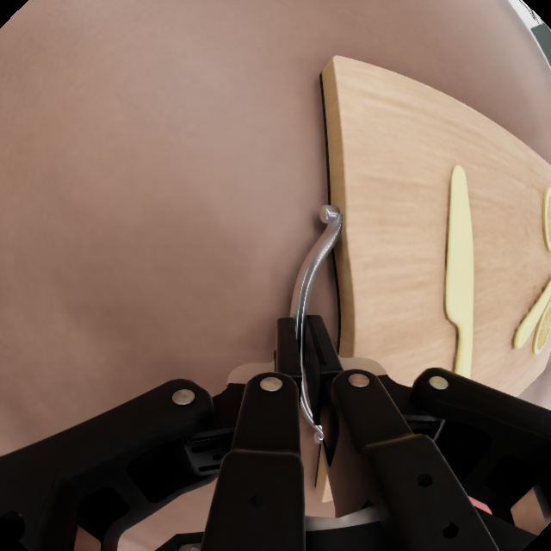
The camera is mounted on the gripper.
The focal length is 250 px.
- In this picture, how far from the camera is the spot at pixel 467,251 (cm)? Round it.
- approx. 10 cm
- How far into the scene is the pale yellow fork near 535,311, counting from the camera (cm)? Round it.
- approx. 13 cm
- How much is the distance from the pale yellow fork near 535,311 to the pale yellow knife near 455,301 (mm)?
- approx. 126 mm
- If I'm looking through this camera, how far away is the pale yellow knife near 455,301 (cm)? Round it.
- approx. 10 cm
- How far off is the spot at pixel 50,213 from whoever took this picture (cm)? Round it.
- approx. 7 cm
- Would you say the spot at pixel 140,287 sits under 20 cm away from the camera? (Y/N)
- Y
